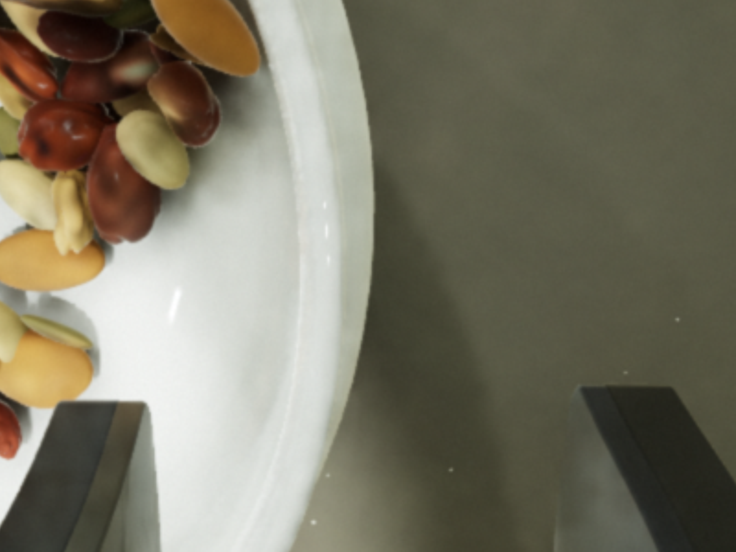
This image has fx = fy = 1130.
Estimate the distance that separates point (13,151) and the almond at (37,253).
Approx. 1.6cm.
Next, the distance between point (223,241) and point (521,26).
Approx. 5.3cm.
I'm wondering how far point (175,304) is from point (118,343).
Approx. 1.3cm.
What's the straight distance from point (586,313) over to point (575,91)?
Approx. 3.5cm.
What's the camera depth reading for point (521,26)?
Approx. 16.6cm.
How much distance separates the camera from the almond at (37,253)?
Approx. 17.0cm.
